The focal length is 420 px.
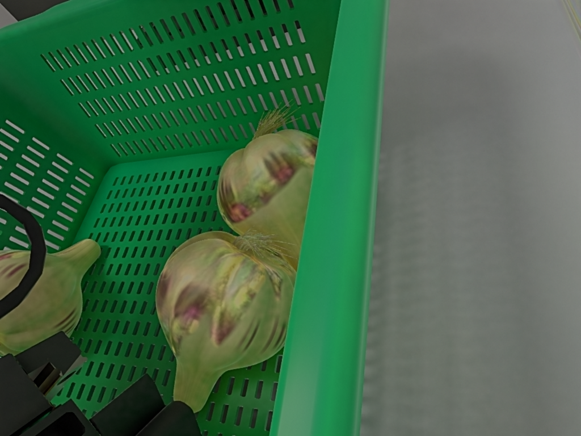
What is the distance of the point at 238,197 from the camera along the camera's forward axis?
0.607 ft

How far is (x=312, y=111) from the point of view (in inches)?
9.77

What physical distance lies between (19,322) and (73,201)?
11.4 centimetres

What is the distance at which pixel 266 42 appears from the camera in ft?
0.73

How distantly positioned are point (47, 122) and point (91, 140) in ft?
0.10

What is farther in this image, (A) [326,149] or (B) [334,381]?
(A) [326,149]

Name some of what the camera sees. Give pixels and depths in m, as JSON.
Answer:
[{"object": "green plastic basket", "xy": [308, 380], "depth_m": 0.080}]

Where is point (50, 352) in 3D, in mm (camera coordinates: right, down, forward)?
(-67, 37, 117)

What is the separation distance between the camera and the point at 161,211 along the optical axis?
278 mm

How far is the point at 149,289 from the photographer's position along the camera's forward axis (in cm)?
24.8

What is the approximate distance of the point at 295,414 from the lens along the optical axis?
7.8cm

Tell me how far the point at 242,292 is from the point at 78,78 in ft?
0.67

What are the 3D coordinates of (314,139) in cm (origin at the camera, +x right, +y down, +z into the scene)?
(1.1, -3.6, 19.4)

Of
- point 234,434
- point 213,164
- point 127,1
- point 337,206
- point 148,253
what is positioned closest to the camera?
point 337,206

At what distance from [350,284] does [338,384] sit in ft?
0.07

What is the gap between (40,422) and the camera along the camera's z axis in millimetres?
93

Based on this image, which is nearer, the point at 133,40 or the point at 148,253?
the point at 133,40

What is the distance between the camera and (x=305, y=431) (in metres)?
0.08
